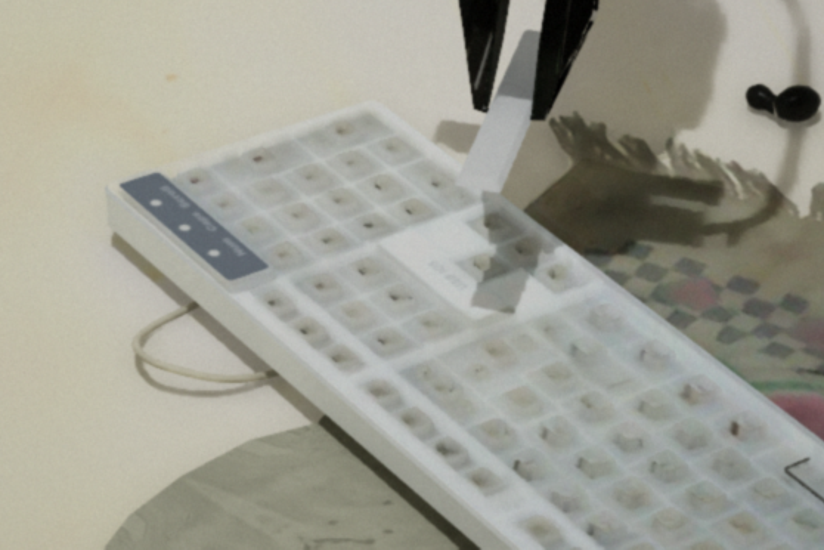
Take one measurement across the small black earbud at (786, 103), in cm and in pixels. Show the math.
Real size ~ 2.9 cm
Edges: (749, 103), (820, 103)
Size in pixels = 820 - 749 = 71 px
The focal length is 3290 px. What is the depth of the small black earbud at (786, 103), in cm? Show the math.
Distance from the camera = focal length * real size / size in pixels = 3290 * 2.9 / 71 = 134.4 cm
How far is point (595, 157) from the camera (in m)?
1.28
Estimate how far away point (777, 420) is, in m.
1.13
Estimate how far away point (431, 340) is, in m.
1.16
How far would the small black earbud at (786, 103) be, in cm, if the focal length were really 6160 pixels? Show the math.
Distance from the camera = focal length * real size / size in pixels = 6160 * 2.9 / 71 = 251.6 cm
